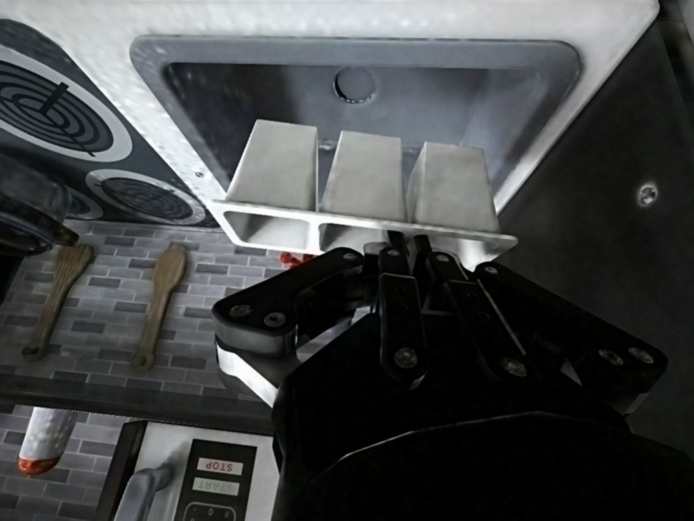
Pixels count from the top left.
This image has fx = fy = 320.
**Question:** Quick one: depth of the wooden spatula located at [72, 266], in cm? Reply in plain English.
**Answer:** In this image, the depth of the wooden spatula located at [72, 266] is roughly 41.5 cm.

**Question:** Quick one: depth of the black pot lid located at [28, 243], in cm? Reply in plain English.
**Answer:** In this image, the depth of the black pot lid located at [28, 243] is roughly 31.2 cm.

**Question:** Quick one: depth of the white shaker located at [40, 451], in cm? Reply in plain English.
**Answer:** In this image, the depth of the white shaker located at [40, 451] is roughly 27.6 cm.

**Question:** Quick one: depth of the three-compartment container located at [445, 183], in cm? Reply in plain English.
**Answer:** In this image, the depth of the three-compartment container located at [445, 183] is roughly 15.4 cm.

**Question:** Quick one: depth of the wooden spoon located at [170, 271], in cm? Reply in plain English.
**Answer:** In this image, the depth of the wooden spoon located at [170, 271] is roughly 40.4 cm.

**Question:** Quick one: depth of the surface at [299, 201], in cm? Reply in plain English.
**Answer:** In this image, the depth of the surface at [299, 201] is roughly 14.3 cm.

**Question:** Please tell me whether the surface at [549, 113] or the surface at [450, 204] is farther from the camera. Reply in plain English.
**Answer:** Of the surface at [549, 113] and the surface at [450, 204], the more remote from the camera is the surface at [549, 113].

